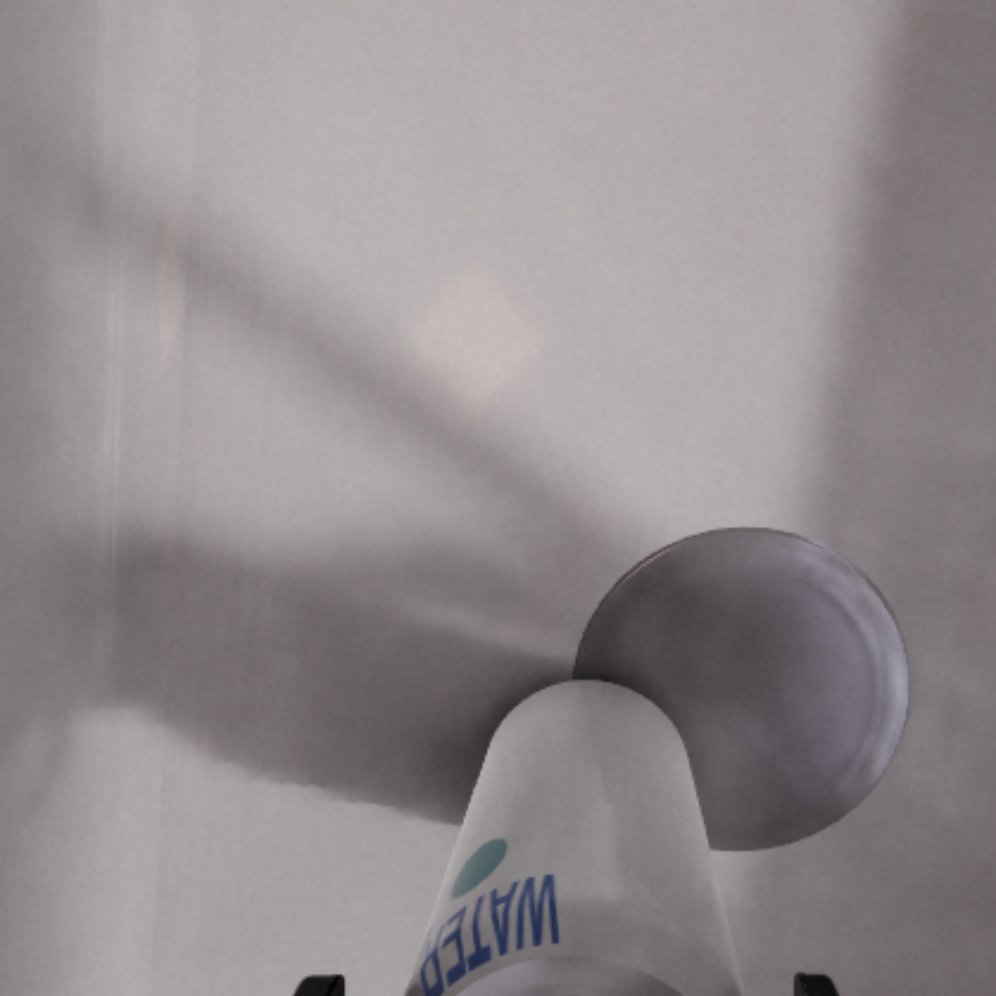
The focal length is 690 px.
The surface at (481, 792) lies to the gripper's left.
The surface at (538, 700) lies to the gripper's left.
The surface at (538, 700) appears at a camera distance of 21 centimeters.
Expressed in the hand's own frame, the displacement to the surface at (540, 768) is 1 centimeter left, 3 centimeters up and 2 centimeters forward.
Measured from the camera, the surface at (481, 792) is 18 centimeters away.
